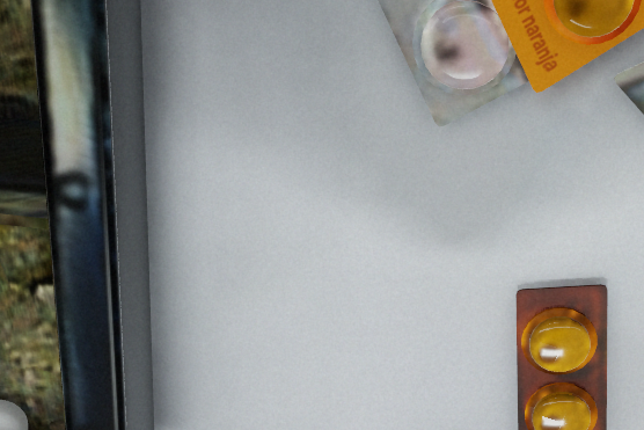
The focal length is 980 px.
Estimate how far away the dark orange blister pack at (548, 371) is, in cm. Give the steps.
Actual size ≈ 1.4 cm
Edge pixels: (516, 372), (606, 370)
Size in pixels = √((606 − 516)² + (372 − 370)²) = 90 px
Distance = focal length × actual size / size in pixels = 980 × 1.4 / 90 = 15.2 cm
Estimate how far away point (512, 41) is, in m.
0.132
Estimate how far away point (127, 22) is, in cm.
13.1
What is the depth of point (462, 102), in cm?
13.9
